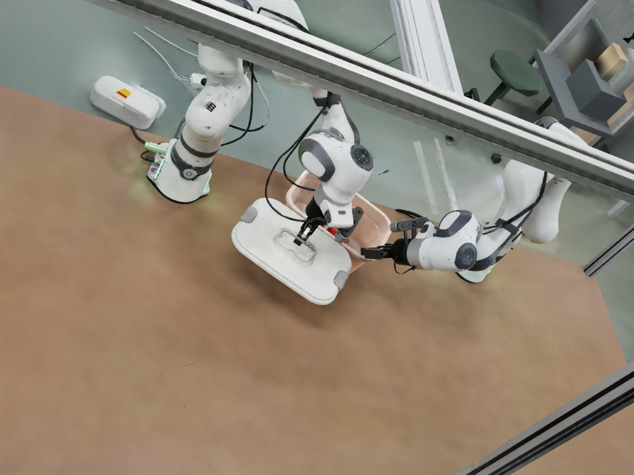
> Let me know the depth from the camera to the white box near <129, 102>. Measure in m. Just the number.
3.17
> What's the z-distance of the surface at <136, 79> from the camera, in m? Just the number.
3.42
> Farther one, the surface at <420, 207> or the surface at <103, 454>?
surface at <420, 207>
